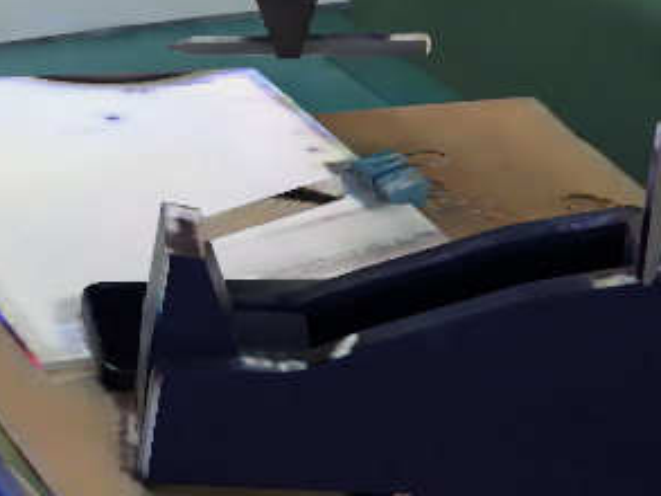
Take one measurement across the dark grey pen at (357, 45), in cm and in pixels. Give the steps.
Real size ≈ 5.8 cm
Opposite edges: (304, 45), (430, 45)
Size in the image = 430 - 304 = 126 px
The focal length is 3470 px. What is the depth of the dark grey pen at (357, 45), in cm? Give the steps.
Distance from the camera = focal length × real size / size in the image = 3470 × 5.8 / 126 = 159.7 cm
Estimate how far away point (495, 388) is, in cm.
130.9
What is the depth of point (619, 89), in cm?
176.6
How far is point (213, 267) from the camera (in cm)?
132.3
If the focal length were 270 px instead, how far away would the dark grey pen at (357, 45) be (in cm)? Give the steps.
Distance from the camera = focal length × real size / size in the image = 270 × 5.8 / 126 = 12.4 cm
